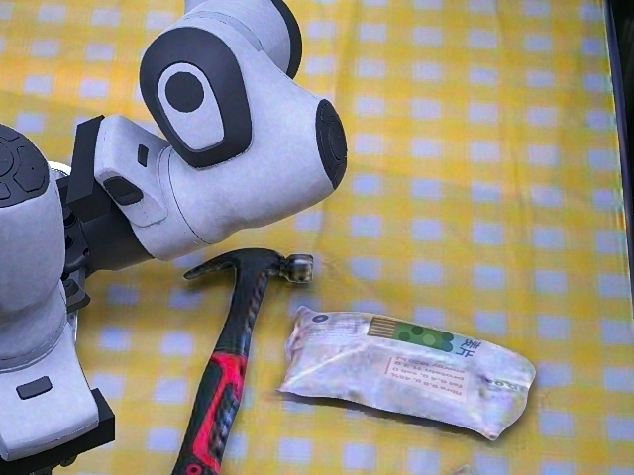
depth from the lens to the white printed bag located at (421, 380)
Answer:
1.78 m
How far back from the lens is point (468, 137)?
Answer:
2.03 m
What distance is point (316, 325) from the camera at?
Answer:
1.83 m
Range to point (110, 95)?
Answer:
2.03 m
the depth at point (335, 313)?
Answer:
1.84 m
